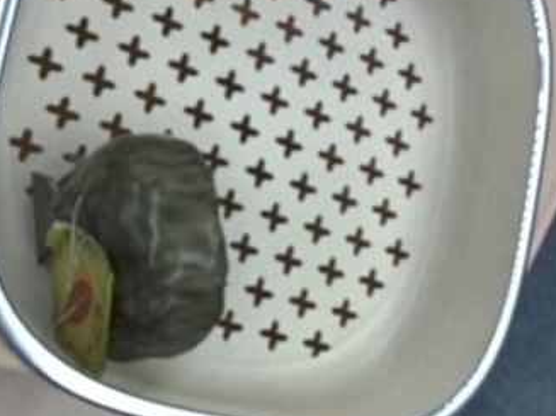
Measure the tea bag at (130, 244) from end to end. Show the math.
Real span ≈ 4.5 cm
Opposite edges: (111, 139), (151, 358)
Span in pixels = √((151 - 111)² + (358 - 139)²) = 223 px
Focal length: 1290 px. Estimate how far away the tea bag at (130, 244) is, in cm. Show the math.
Depth = focal length · real span / span in pixels = 1290 · 4.5 / 223 = 26.0 cm
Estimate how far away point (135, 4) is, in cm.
29.6
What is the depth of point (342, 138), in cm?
32.9
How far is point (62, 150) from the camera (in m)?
0.284
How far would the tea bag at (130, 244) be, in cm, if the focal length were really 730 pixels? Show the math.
Depth = focal length · real span / span in pixels = 730 · 4.5 / 223 = 14.7 cm
